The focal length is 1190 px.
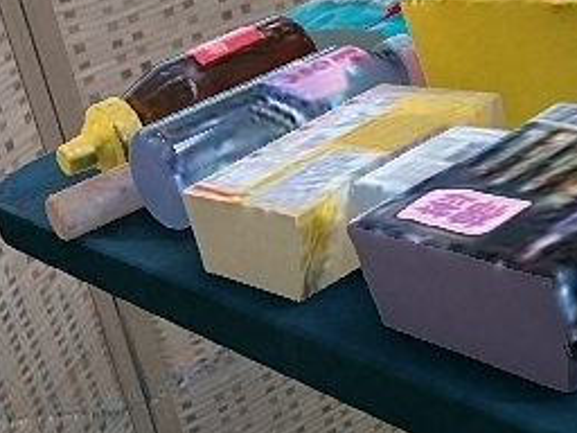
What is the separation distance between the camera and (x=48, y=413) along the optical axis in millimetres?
1102

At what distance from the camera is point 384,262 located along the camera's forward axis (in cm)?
42.9

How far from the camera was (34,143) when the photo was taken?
3.613 feet

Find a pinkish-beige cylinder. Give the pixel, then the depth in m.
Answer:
[61, 210], 0.587 m

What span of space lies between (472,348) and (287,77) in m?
0.219

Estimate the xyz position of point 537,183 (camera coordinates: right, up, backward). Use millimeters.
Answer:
(86, 12, -430)

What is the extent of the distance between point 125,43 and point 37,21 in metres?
0.096

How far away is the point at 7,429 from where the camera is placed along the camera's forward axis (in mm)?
1045

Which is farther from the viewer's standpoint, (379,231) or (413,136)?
(413,136)

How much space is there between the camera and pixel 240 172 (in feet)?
1.708

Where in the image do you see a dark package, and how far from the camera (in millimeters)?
(553, 246), 385 millimeters

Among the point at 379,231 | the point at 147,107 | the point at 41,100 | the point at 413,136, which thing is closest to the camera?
the point at 379,231

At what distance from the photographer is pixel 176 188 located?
1.815 ft

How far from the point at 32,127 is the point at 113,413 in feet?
1.015

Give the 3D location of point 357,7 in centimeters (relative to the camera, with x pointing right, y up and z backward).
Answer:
(4.0, 12.2, -70.5)

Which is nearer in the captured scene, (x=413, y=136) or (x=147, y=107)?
(x=413, y=136)

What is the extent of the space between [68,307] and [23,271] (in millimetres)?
80

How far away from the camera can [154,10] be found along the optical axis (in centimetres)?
116.4

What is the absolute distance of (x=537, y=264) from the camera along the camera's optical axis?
37.7 centimetres
